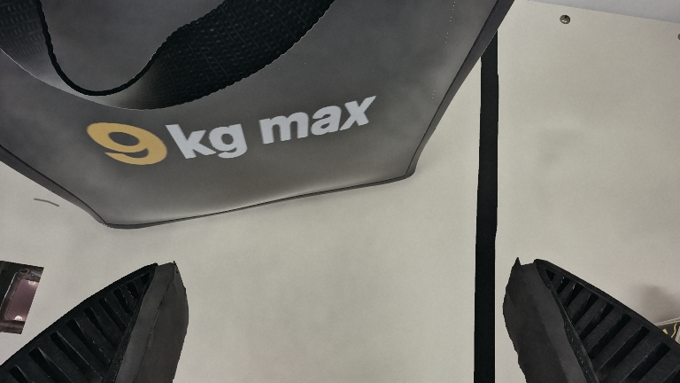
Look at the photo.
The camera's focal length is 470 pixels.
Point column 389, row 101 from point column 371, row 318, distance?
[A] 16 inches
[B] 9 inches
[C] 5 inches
B

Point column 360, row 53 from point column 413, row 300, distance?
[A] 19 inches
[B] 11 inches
B

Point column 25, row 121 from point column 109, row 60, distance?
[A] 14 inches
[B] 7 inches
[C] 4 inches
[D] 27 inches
C

